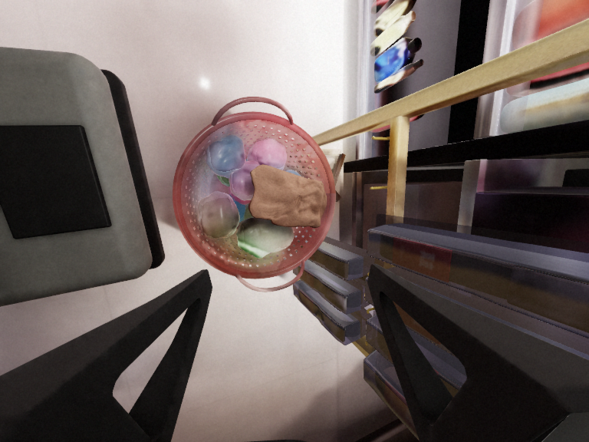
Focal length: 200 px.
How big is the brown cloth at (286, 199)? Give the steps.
True span: about 16.6 cm
Edges: (254, 189), (324, 211)
Span in pixels = sqrt((324 - 254)^2 + (211 - 189)^2) = 73 px
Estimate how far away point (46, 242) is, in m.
0.400
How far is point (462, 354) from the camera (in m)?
0.056
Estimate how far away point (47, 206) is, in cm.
38.7
